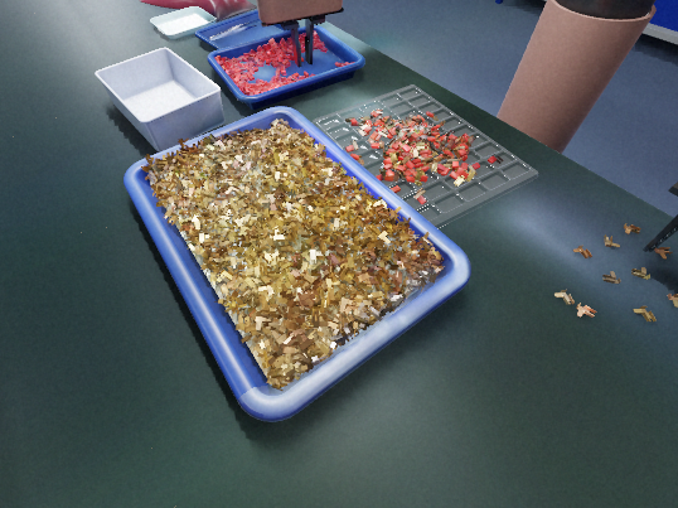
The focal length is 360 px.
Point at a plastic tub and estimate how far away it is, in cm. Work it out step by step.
Position in the image: (166, 105)
Endpoints: (123, 114), (205, 76)
Size in the image = sqrt((205 - 123)^2 + (114 - 76)^2) = 90 px
Real size: about 14.3 cm
Depth = focal length * real size / size in the image = 360 * 14.3 / 90 = 57.2 cm
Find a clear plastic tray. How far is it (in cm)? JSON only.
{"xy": [411, 97], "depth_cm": 60.3}
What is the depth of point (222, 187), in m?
0.44
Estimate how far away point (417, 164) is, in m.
0.49
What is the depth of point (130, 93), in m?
0.62
